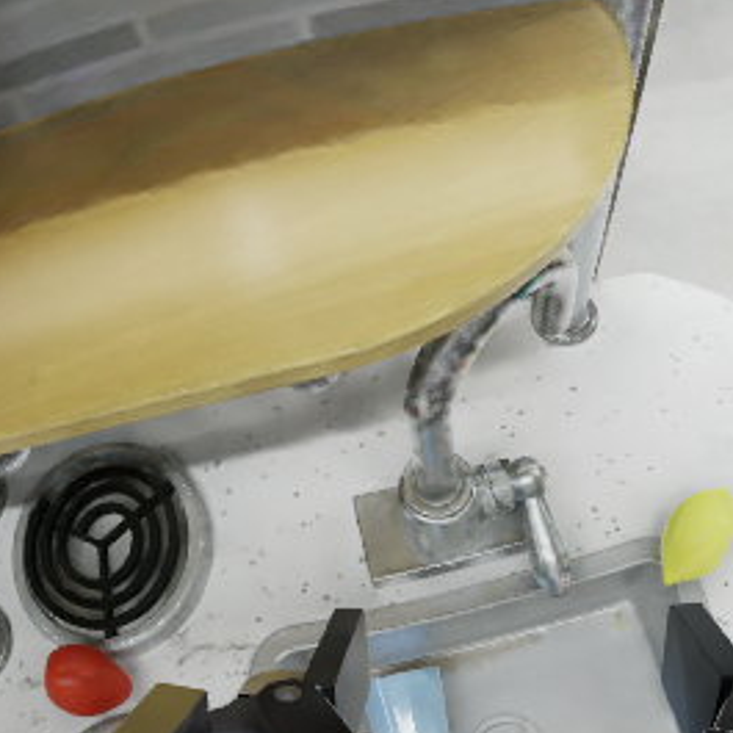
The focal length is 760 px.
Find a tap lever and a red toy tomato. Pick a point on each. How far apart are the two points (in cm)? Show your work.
Tap lever: pixel (524, 477), depth ≈ 37.3 cm
Red toy tomato: pixel (81, 676), depth ≈ 33.1 cm
Difference across the image ≈ 25.3 cm
Depth difference = 37.3 − 33.1 = 4.2 cm
Distance = √(difference across the image² + depth difference²) = √(25.3² + 4.2²) = 25.6 cm
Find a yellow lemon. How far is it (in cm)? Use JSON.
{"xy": [698, 526], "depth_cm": 37.5}
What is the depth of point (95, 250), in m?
0.208
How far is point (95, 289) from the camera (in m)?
0.201
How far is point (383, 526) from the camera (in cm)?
39.7
